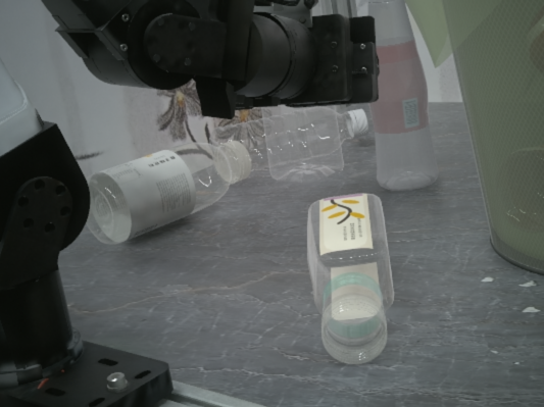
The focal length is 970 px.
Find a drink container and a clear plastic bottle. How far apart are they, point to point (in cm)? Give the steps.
Drink container: pixel (196, 167), depth ≈ 90.9 cm
Clear plastic bottle: pixel (342, 261), depth ≈ 61.7 cm
Offset in the image plane ≈ 13.6 cm
Depth offset = 90.9 − 61.7 = 29.2 cm
Straight-line distance = √(offset in the image plane² + depth offset²) = √(13.6² + 29.2²) = 32.2 cm
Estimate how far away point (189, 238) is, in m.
0.869
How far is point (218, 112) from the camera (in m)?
0.654
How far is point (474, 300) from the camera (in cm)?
64.3
